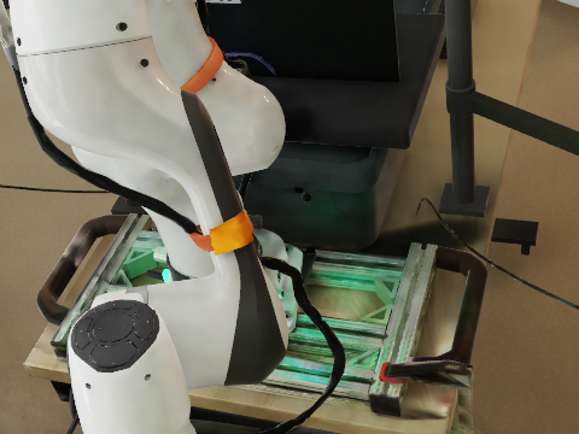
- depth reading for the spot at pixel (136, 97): 0.7 m
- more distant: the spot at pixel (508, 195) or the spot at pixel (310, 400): the spot at pixel (508, 195)
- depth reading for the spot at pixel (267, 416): 1.2 m
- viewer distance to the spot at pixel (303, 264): 1.3 m
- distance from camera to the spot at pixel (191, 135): 0.7 m
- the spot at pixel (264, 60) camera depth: 1.3 m
